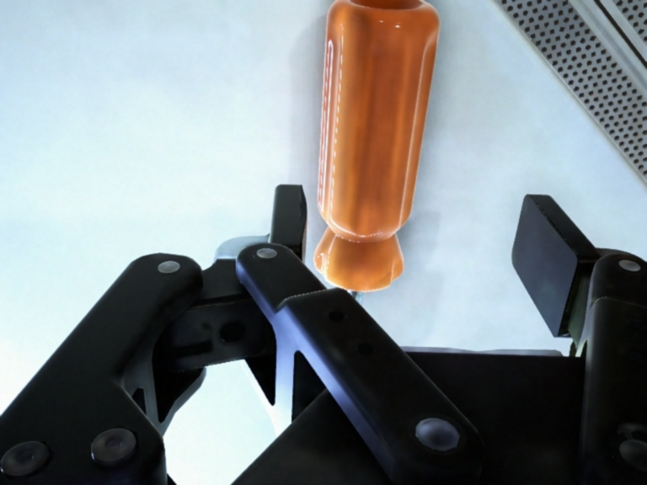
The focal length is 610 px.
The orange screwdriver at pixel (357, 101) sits 16.4 cm from the camera.
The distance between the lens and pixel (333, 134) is 17.5 cm.
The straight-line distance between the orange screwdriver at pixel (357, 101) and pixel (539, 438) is 10.5 cm.
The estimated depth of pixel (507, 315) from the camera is 23.2 cm.
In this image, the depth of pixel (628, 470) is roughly 7.1 cm.
